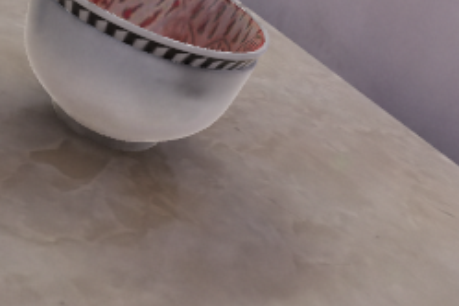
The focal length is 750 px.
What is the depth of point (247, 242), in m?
0.351
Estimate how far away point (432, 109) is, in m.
0.639
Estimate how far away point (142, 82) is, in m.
0.328
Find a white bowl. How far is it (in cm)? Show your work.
Pixel: (111, 89)
Edge pixels: (24, 38), (217, 117)
Apparent span = sqrt((217 - 24)**2 + (117 - 38)**2) = 209 px
Actual span ~ 9.8 cm
Depth = focal length * actual span / apparent span = 750 * 9.8 / 209 = 35.2 cm
